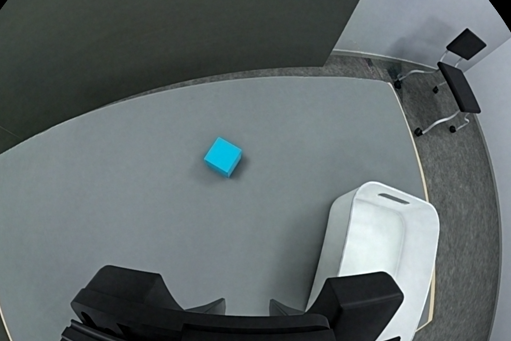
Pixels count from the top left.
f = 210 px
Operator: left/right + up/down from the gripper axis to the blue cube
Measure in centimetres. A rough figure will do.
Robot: 4 cm left / 8 cm up
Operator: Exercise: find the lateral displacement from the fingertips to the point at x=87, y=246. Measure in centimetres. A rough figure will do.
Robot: 29 cm left
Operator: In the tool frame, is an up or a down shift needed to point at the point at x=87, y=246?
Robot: down
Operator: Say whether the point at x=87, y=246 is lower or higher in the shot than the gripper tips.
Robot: higher
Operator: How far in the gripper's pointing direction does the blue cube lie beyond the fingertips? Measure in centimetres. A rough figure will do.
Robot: 19 cm
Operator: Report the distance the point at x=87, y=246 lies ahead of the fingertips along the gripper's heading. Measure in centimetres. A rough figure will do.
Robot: 13 cm
